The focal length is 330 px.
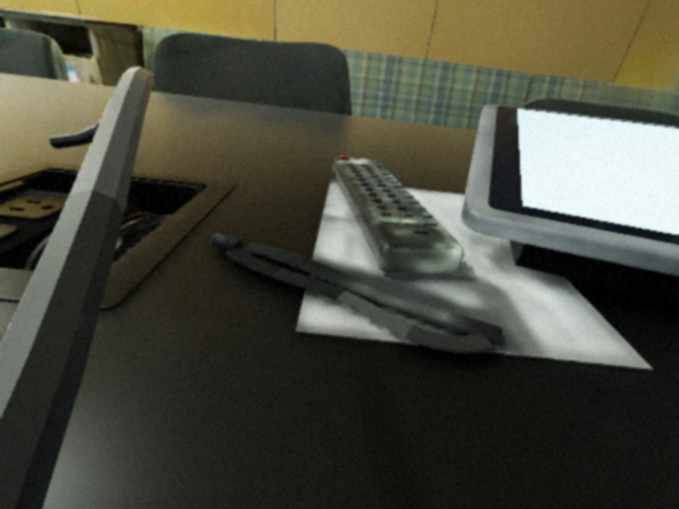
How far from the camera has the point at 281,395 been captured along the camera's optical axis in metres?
0.105

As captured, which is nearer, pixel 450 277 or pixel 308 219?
pixel 450 277

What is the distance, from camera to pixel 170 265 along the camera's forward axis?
160 millimetres

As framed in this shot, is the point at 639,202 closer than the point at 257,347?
No

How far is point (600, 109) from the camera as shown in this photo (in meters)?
0.812

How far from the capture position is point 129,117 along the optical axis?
0.205ft

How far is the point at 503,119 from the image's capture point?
0.856 feet

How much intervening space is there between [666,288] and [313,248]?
0.611 feet

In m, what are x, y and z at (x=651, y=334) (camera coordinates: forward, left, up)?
(0.152, -0.144, -0.037)

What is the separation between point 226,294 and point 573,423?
13.7cm

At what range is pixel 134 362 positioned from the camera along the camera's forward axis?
0.110 meters

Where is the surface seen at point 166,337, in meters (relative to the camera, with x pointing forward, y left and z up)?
(0.121, 0.063, -0.030)

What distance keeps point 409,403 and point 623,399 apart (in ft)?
0.261

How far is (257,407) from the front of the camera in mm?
100

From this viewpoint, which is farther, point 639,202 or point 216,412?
point 639,202

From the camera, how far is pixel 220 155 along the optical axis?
0.338m

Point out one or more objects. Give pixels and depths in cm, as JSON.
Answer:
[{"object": "tablet", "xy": [622, 233], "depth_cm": 15.2}, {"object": "remote control", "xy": [421, 239], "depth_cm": 16.8}, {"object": "dark grey strap", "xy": [329, 289], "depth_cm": 14.6}]

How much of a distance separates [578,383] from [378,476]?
3.40 inches
